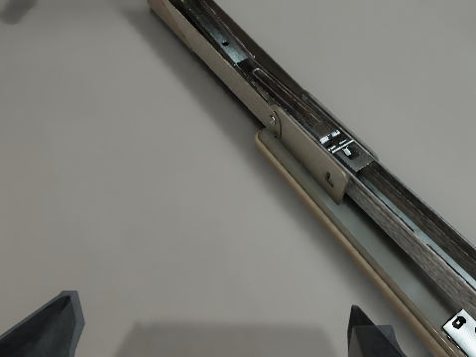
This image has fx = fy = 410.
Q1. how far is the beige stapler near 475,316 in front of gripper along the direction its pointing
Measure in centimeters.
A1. Around 3.1 centimeters to go.

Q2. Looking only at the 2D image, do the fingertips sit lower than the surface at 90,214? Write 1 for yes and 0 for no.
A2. 1.

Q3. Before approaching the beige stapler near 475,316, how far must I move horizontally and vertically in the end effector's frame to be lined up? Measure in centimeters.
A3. Move 8.9 centimeters right and 3.3 centimeters down.

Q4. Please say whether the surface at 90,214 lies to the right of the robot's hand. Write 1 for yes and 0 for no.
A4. 0

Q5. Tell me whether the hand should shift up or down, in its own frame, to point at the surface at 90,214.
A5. Go down.

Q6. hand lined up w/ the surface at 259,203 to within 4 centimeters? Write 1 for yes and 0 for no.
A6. 1

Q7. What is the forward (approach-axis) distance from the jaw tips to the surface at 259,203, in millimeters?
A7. 95 millimeters forward.

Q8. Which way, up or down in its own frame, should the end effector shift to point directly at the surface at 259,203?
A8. The gripper should go down.

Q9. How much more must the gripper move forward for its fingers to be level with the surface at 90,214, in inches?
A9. That'd be 3.4 inches.

